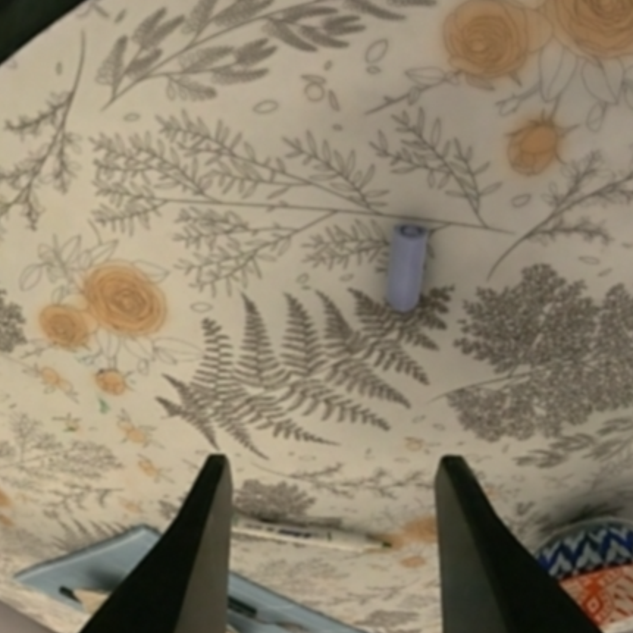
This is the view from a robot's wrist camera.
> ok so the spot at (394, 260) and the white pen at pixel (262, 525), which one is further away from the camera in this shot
white pen at pixel (262, 525)
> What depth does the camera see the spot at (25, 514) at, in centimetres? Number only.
37.0
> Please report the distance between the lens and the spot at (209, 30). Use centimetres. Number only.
13.9
